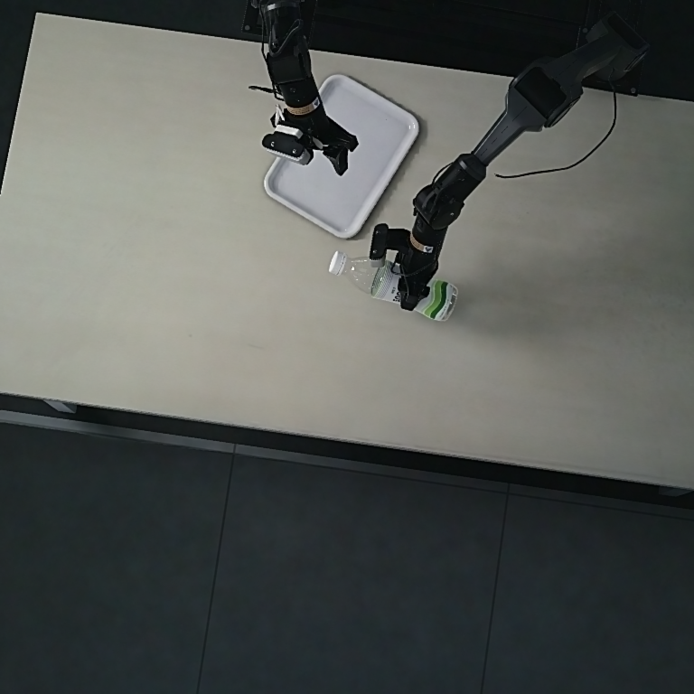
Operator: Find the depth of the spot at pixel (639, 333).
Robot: The spot at pixel (639, 333) sits about 3.44 m away.
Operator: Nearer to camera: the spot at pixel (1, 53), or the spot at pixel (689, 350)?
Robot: The spot at pixel (689, 350) is nearer.
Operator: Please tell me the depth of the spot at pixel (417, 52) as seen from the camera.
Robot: Maybe 4.08 m.
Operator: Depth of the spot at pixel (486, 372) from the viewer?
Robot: Depth: 3.43 m.
